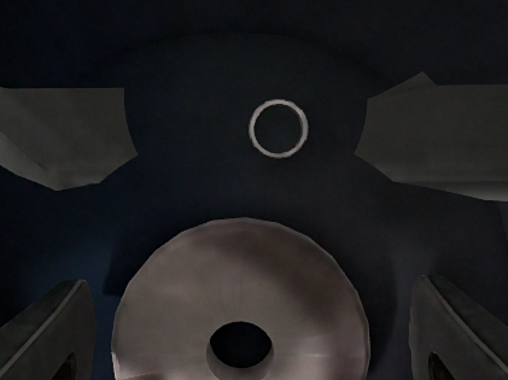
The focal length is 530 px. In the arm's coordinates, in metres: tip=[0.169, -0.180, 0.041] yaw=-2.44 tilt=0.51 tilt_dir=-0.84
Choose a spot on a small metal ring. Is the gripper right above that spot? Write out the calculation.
Small metal ring: at (303, 121)
Where the gripper would land: (251, 288)
Error right in the picture ≈ 0.010 m
Error up in the picture ≈ 0.036 m
Picture right, in the arm's axes = (cos(yaw), sin(yaw)) = (cos(-2.44), sin(-2.44)) = (-0.764, -0.645)
Picture up, in the arm's axes = (-sin(yaw), cos(yaw)) = (0.645, -0.764)
Move = error right * picture right + error up * picture up = 0.010 * (-0.764, -0.645) + 0.036 * (0.645, -0.764) = (0.016, -0.034) m
Target = tip + move = (0.169, -0.180) + (0.016, -0.034) = (0.185, -0.214) m
Distance to move = sqrt(0.016^2 + (-0.034)^2) = 0.038 m
Lined up (within 0.02 m)? 0.038 >= 0.02, so no
